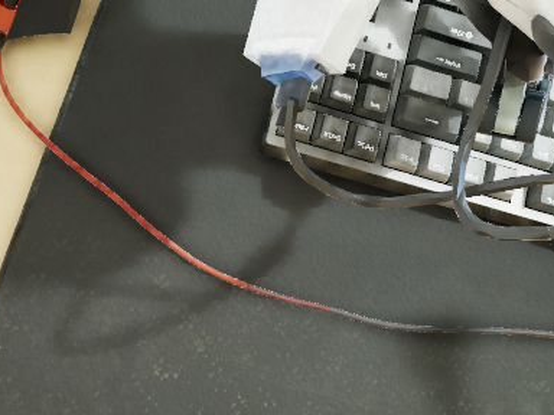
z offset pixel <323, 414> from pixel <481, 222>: 19.4cm.
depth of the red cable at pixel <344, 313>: 50.4cm.
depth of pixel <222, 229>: 50.2cm.
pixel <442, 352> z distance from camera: 51.2cm.
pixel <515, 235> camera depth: 29.4cm.
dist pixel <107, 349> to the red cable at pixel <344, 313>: 13.5cm.
